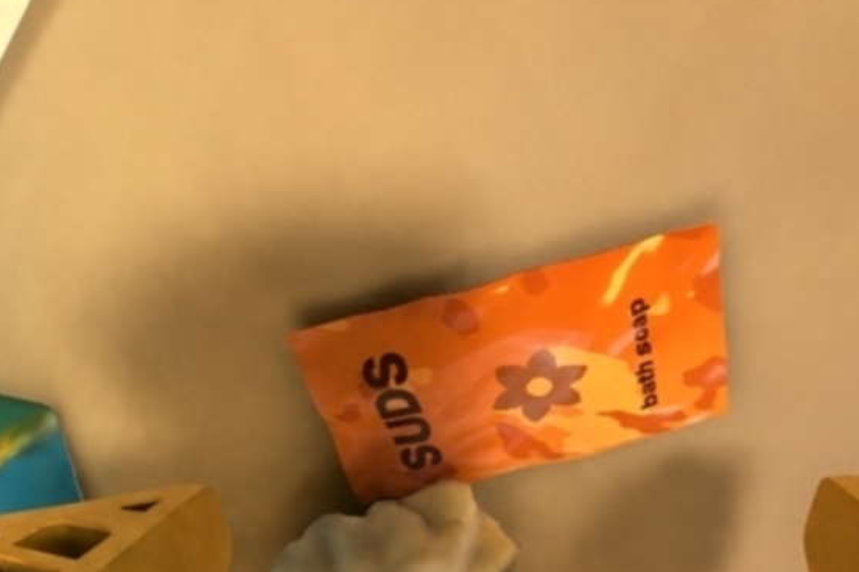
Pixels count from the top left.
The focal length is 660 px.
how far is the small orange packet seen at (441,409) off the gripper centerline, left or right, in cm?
1.4 centimeters left
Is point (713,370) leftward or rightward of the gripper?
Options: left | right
right
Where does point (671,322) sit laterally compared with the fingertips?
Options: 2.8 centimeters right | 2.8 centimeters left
2.8 centimeters right
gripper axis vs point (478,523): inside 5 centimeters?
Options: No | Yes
Yes
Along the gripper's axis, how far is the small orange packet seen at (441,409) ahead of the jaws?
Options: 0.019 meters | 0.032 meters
0.032 meters
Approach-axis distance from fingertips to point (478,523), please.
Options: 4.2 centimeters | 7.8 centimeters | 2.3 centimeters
2.3 centimeters
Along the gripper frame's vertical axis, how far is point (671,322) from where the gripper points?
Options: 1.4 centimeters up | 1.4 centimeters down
1.4 centimeters up
